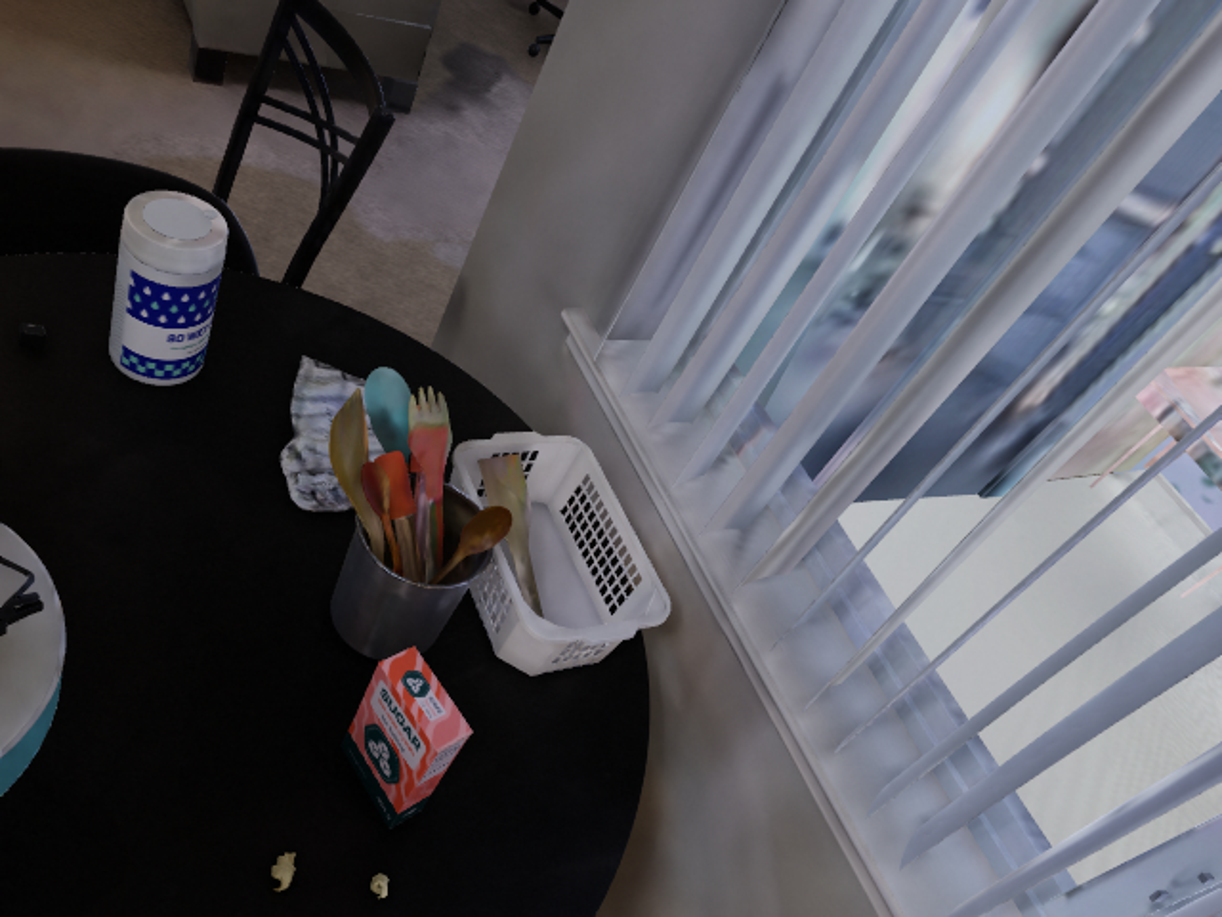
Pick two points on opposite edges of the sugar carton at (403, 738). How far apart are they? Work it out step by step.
Actual size ≈ 11.7 cm
Edges: (368, 686), (435, 786)
Size in pixels = sqrt((435 - 368)^2 + (786 - 686)^2) = 120 px
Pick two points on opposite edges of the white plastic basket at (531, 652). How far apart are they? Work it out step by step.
Actual size ≈ 29.8 cm
Edges: (505, 434), (596, 662)
Size in pixels = sqrt((596 - 505)^2 + (662 - 434)^2) = 245 px
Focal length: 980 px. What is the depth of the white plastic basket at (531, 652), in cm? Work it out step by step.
Distance from the camera = focal length * actual size / size in pixels = 980 * 29.8 / 245 = 119.2 cm
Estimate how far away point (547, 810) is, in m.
1.031
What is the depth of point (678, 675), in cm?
127.9
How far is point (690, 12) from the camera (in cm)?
119.7
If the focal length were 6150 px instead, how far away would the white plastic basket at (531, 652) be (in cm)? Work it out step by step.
Distance from the camera = focal length * actual size / size in pixels = 6150 * 29.8 / 245 = 748.0 cm
